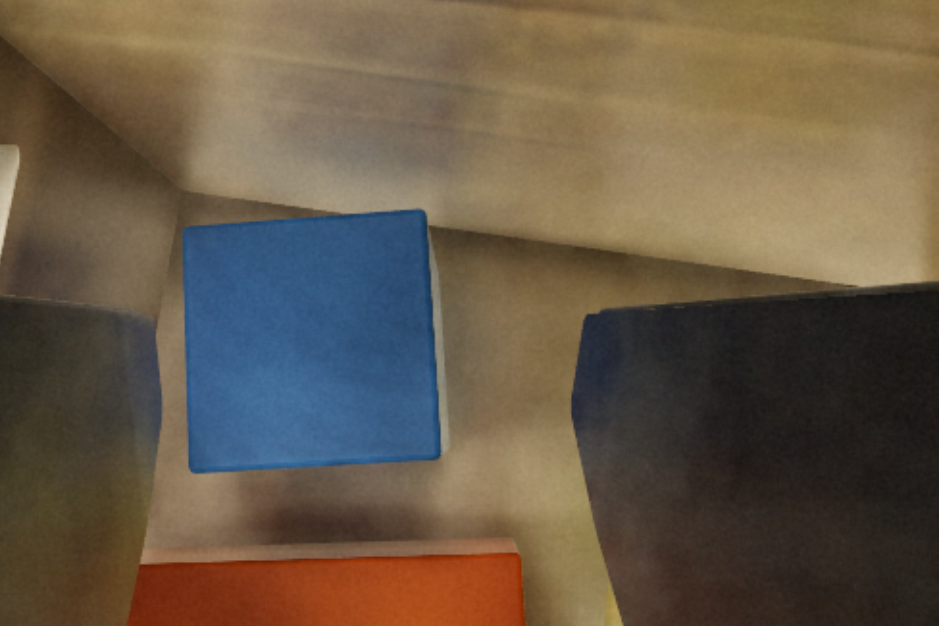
Would you say the blue rectangular block at (291,326) is less than 4 inches from the gripper's fingertips? (yes/no)
=> yes
How much left-right adjustment before the fingers are lined up with the spot at pixel (489,338) (inches)?
=> right 0.9
need to line the fingers up with the spot at pixel (166,172), which way, left or right?
=> left
Looking at this photo, what's the depth of the spot at pixel (489,338) (inches)? Leave out the unit.
=> 8.3
the depth at the spot at pixel (166,172) (inches)? Leave out the unit.
=> 8.0
